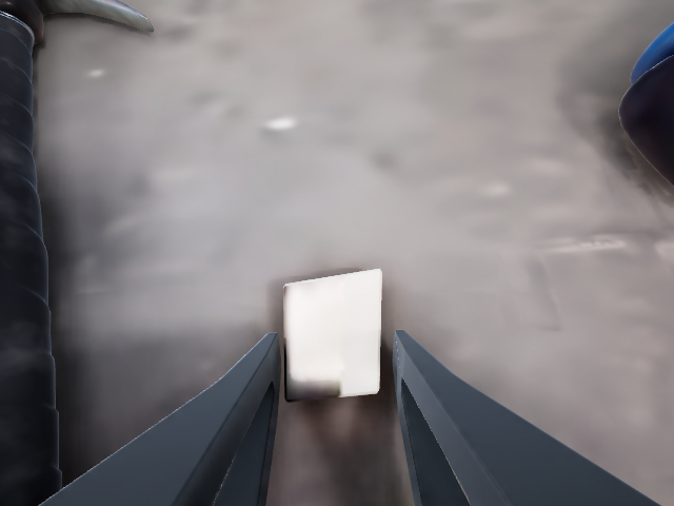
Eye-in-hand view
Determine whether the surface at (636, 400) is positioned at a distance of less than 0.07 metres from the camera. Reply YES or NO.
NO
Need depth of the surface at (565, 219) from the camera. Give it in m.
roughly 0.140 metres
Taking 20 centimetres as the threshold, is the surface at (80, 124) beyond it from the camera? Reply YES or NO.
NO
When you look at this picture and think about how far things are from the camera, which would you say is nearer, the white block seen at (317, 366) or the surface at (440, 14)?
the white block seen at (317, 366)
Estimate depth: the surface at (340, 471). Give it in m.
roughly 0.110 metres
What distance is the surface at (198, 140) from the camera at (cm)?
roughly 15.3 centimetres
